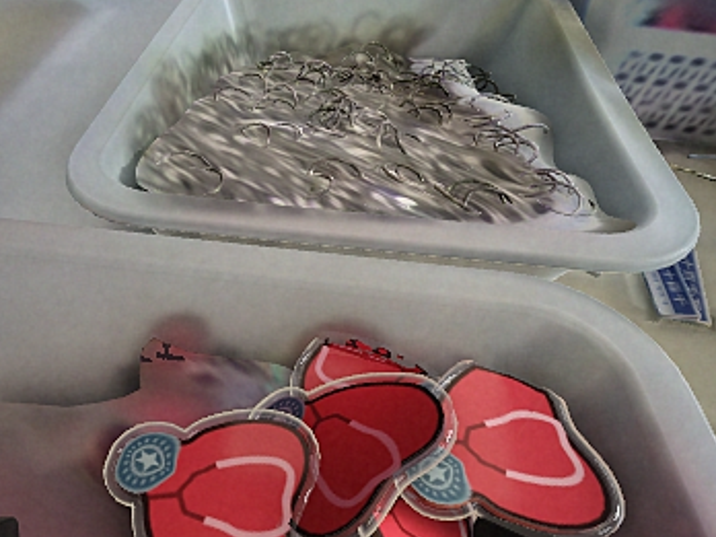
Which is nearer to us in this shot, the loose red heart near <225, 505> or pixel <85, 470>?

The loose red heart near <225, 505>.

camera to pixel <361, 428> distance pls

0.138 meters.

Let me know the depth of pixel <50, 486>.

0.140 meters.

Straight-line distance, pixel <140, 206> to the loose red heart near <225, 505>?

0.117 meters.

